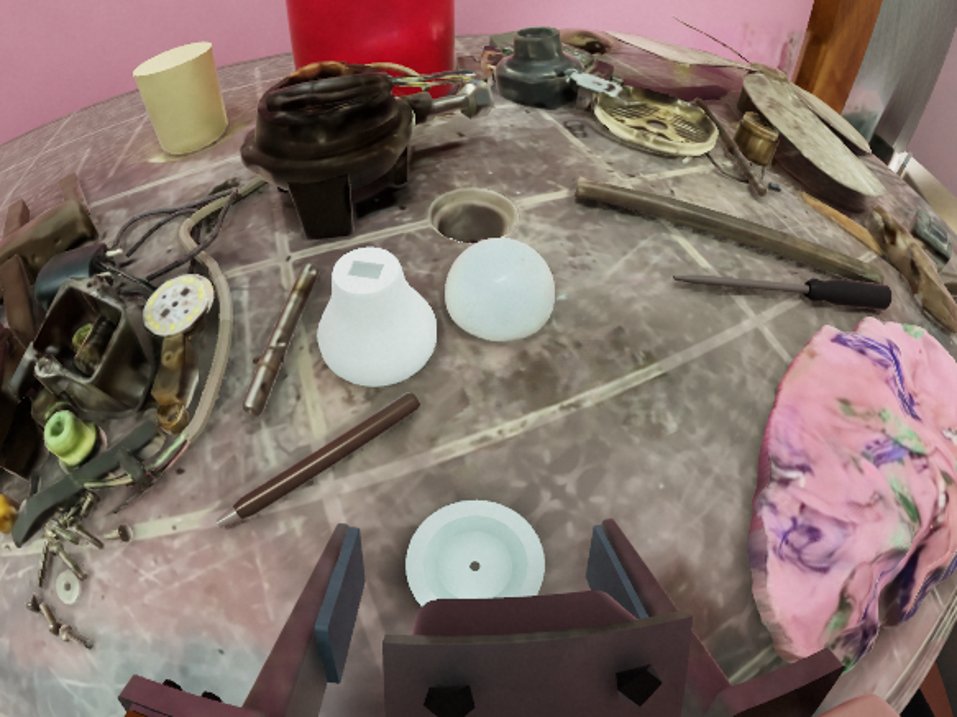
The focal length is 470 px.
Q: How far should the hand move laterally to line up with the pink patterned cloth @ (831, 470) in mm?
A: Right by 165 millimeters.
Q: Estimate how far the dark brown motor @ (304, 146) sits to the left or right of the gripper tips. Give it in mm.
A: Left by 85 millimeters.
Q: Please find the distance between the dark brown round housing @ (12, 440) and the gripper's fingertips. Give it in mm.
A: 243 millimeters.
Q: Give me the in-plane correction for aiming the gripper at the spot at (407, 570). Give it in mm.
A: Left by 23 millimeters, then down by 24 millimeters.
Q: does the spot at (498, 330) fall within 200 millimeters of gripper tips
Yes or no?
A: Yes.
